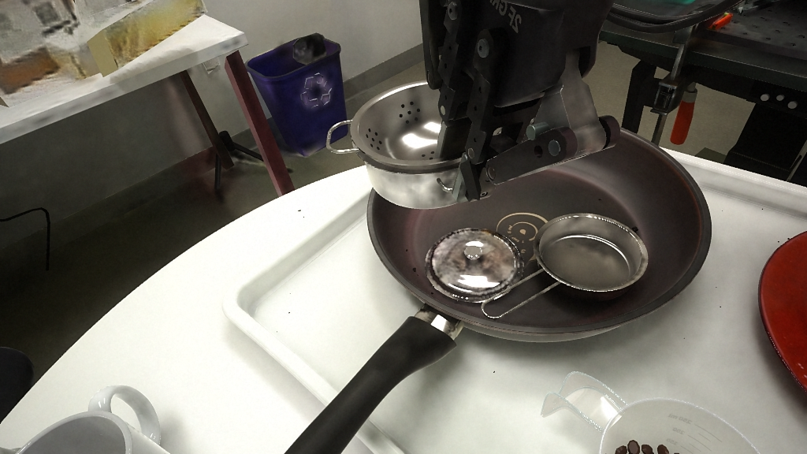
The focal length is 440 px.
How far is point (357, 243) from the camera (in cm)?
48.7
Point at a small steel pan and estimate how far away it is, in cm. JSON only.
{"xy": [588, 243], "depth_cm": 43.8}
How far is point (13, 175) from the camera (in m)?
1.508
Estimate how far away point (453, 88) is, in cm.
20.9
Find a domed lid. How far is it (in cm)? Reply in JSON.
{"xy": [475, 277], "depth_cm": 41.1}
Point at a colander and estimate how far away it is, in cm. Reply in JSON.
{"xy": [385, 128], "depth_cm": 31.5}
